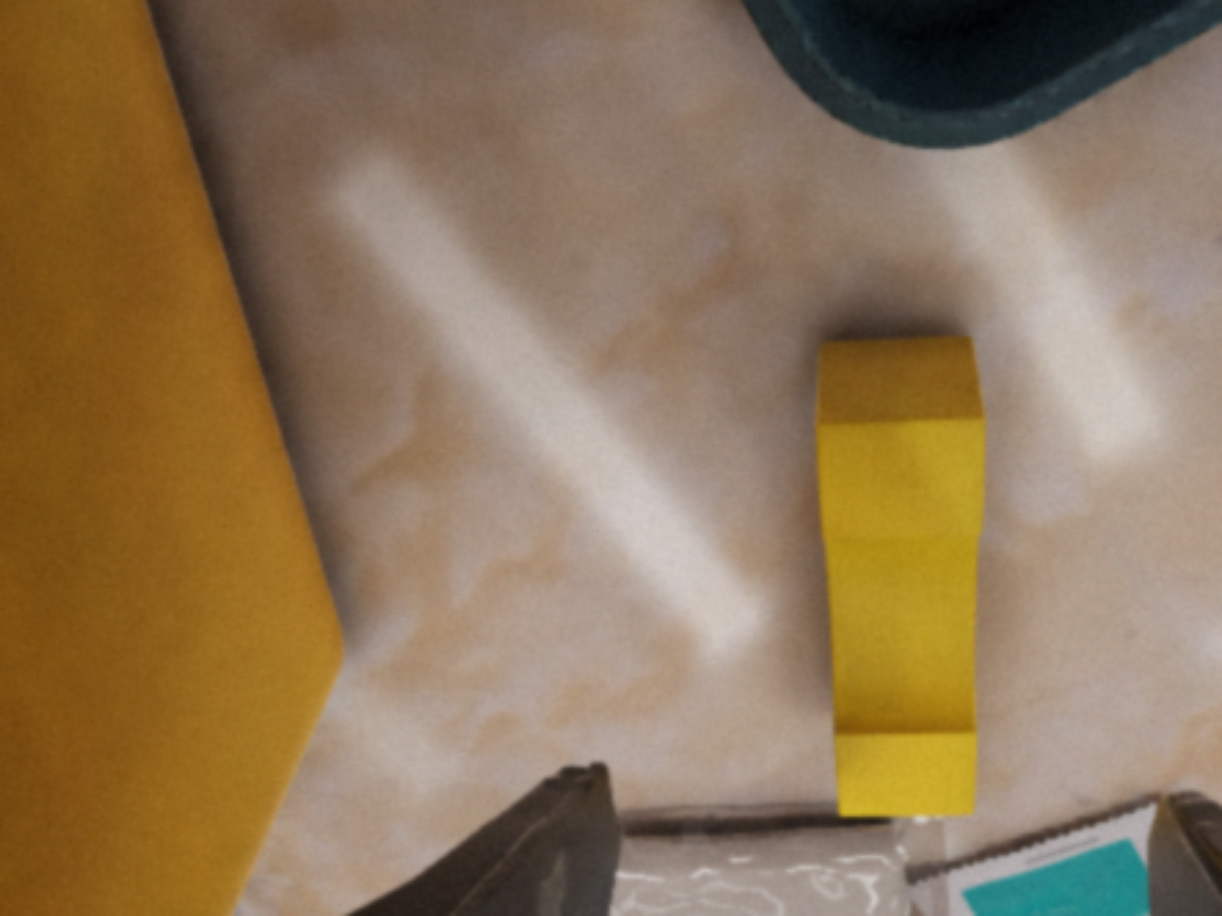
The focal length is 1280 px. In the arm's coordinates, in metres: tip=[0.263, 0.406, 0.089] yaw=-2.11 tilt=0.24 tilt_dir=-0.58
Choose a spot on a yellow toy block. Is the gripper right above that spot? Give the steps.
Yellow toy block: at (873, 486)
Where the gripper would land: (868, 507)
Gap right in the picture ≈ 0.002 m
Gap up in the picture ≈ 0.003 m
Picture right, in the arm's axes = (cos(yaw), sin(yaw)) = (cos(-2.11), sin(-2.11)) = (-0.513, -0.858)
Picture up, in the arm's axes = (-sin(yaw), cos(yaw)) = (0.858, -0.513)
Move = gap right * picture right + gap up * picture up = 0.002 * (-0.513, -0.858) + 0.003 * (0.858, -0.513) = (0.002, -0.003) m
New position = tip + move = (0.263, 0.406) + (0.002, -0.003) = (0.265, 0.403) m
Length of the move = sqrt(0.002^2 + (-0.003)^2) = 0.004 m
Lined up (within 0.02 m)? 0.004 < 0.02, so yes
